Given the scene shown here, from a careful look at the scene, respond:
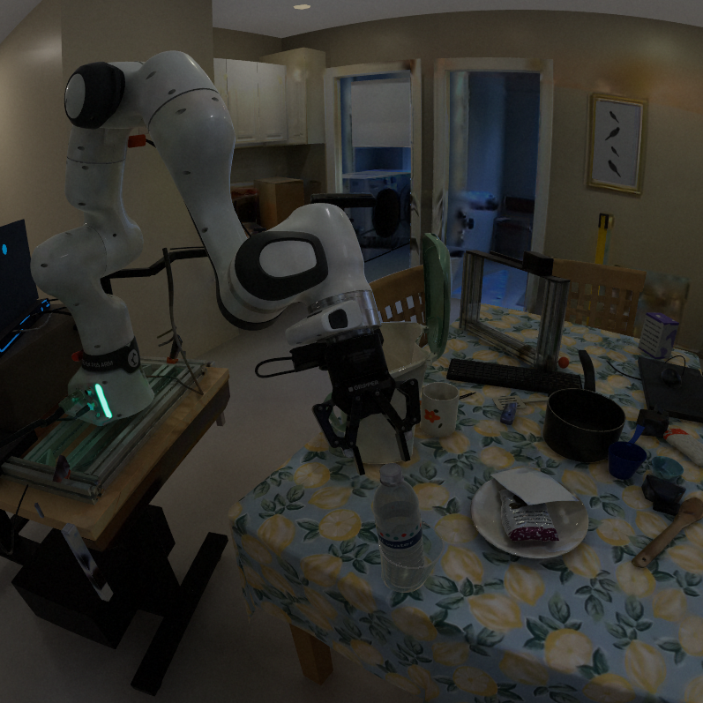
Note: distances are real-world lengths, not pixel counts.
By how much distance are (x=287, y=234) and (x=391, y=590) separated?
54.1 cm

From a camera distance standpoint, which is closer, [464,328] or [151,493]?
[151,493]

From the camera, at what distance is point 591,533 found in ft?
2.38

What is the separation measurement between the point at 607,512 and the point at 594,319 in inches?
46.47

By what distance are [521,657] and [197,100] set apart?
0.87 meters

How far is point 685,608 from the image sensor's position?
0.54m

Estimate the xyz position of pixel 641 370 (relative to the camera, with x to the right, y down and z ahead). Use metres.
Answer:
(0.885, 0.047, 1.238)

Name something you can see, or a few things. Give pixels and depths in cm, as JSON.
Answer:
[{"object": "black pot", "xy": [585, 423], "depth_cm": 103.4}]

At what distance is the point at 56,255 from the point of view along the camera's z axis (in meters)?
0.69

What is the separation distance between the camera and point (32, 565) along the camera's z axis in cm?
114.1

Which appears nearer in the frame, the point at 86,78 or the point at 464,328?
the point at 86,78

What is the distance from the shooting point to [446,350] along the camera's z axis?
1.43 m

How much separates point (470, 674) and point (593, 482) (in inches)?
18.54

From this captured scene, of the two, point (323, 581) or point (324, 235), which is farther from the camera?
point (323, 581)

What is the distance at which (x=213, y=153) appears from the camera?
0.55m

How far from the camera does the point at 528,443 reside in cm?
98.5

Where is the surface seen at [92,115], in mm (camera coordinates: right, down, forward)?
(-365, -337, 534)

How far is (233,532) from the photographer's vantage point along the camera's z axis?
0.82m
